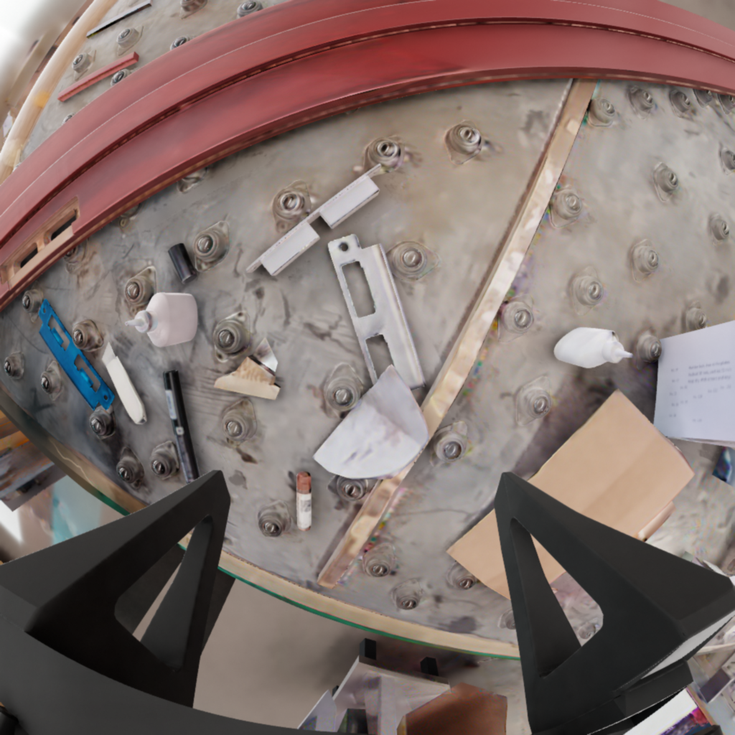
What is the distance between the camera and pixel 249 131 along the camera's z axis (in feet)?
0.701

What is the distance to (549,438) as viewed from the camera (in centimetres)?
29.3

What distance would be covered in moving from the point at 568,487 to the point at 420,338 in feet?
0.604

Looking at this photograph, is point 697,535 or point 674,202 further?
point 697,535

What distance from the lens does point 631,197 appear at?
0.833 feet

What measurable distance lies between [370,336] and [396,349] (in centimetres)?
2.2

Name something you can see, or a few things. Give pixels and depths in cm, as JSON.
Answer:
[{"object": "whitish metal strip", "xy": [288, 243], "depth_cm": 25.1}, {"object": "black marker pen", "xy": [193, 474], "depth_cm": 28.5}, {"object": "white glue bottle", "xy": [164, 327], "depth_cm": 22.4}, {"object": "creased whitish sheet", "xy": [382, 420], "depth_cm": 27.9}, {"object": "silver strike plate", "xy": [392, 316], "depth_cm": 27.1}, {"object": "blue strike plate", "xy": [79, 380], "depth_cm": 28.3}]

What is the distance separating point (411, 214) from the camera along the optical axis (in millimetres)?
263

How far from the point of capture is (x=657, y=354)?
263 millimetres

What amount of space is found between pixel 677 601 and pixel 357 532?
11.33 inches

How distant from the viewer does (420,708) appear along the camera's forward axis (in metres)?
1.133

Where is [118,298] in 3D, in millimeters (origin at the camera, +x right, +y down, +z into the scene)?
(-229, -63, 273)

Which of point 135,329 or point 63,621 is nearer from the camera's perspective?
point 63,621

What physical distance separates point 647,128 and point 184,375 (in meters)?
0.527

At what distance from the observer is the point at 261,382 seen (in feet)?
0.906

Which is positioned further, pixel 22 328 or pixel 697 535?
pixel 697 535

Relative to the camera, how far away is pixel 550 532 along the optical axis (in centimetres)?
6.9

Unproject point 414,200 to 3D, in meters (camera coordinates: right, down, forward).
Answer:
(0.037, -0.131, 0.261)
